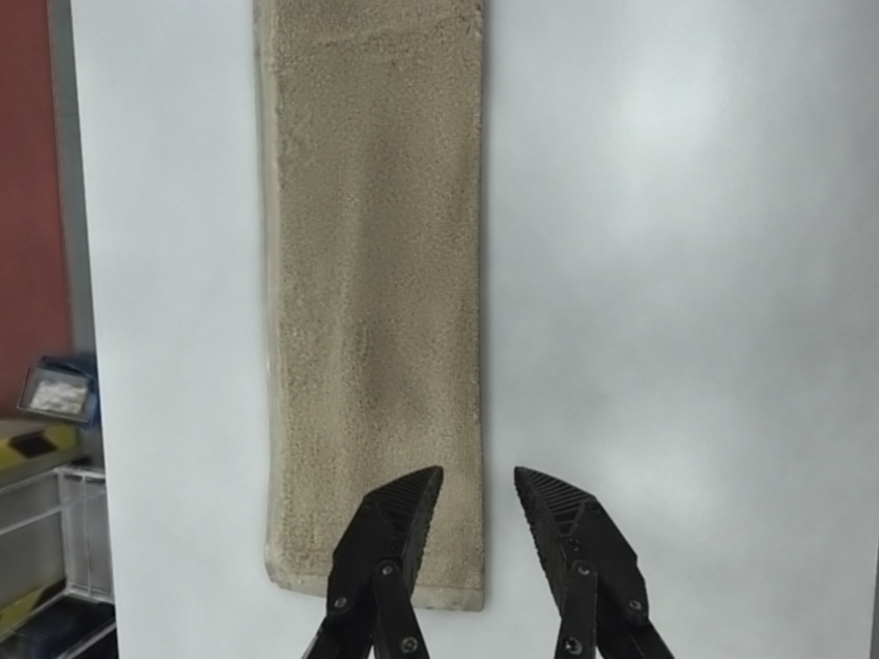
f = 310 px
My fingers vs pixel (187, 601): how far apart, left to right?
Left 0.254 meters
how far to pixel (562, 433) from the fingertips
0.067 meters
Is pixel (358, 188) on the left or right of the gripper as seen in the photo?
Left
For pointing straight at pixel (358, 188), is the needed shift up or down in the camera frame?
Up
Give the along-axis distance from the fingertip plane to pixel (187, 601).
0.077 meters
